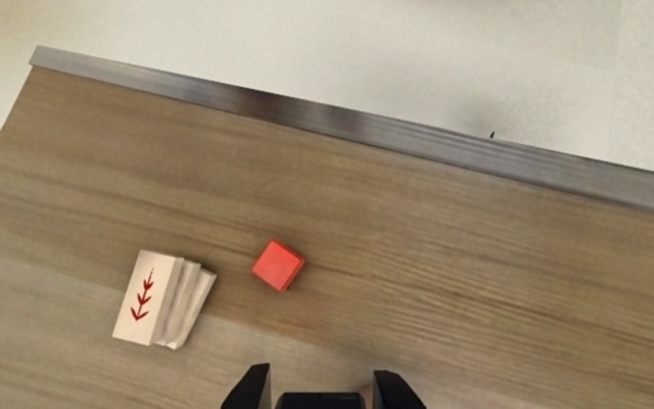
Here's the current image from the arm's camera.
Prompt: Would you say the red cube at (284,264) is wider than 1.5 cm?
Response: yep

